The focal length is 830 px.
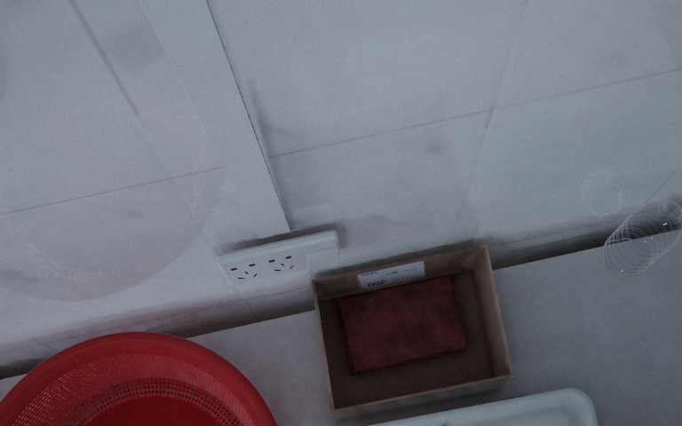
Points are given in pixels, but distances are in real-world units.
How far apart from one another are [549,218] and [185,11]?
633mm

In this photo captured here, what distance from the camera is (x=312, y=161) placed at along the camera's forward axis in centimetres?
65.5

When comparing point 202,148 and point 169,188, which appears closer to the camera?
point 202,148

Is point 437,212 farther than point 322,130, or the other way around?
point 437,212

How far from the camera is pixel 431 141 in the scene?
66.9 cm

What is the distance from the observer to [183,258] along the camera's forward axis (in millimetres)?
808

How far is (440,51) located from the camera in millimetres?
532

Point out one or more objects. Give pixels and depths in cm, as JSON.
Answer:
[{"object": "white wall socket", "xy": [282, 258], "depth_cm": 81.6}, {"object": "clear water bottle", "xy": [638, 231], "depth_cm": 92.0}, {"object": "dark red block", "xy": [368, 335], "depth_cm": 100.1}]

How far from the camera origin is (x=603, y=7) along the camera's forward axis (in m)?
0.525

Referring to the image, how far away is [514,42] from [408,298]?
0.520 metres

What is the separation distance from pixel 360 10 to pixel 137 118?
0.532 ft

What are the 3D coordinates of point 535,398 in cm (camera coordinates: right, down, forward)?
(21.1, 20.1, 90.2)

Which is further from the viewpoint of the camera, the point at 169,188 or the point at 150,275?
the point at 150,275

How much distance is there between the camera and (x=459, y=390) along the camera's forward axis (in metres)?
0.935

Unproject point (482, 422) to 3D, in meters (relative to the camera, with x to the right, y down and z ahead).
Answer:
(0.155, 0.229, 0.910)

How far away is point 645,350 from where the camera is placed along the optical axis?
3.328 ft

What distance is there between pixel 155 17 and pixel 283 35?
7.8 centimetres

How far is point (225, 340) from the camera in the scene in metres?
1.031
